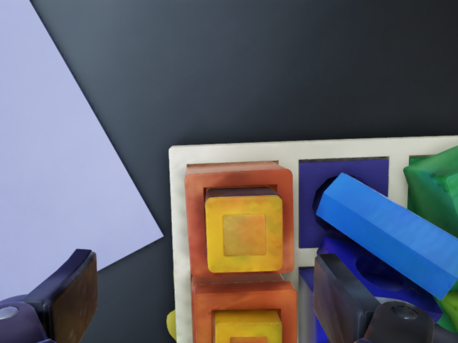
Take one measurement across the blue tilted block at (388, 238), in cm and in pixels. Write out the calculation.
Physical size ≈ 3.0 cm
Endpoints: (377, 256), (409, 210)
Size in pixels = √((409 - 377)² + (256 - 210)²) = 56 px
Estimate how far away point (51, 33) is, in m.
0.229
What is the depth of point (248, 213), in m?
0.167
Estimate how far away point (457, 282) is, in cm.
21.2
